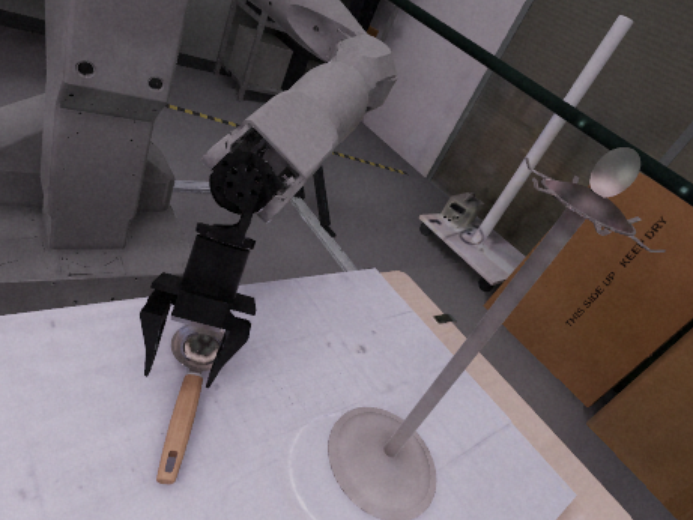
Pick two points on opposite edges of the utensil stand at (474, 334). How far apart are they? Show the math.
Physical size ≈ 44.5 cm
Opposite edges: (337, 482), (640, 156)
Size in the image = √((640 − 337)² + (482 − 156)²) = 445 px
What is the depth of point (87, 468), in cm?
41.6
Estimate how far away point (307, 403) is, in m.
0.58
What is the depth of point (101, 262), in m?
1.11
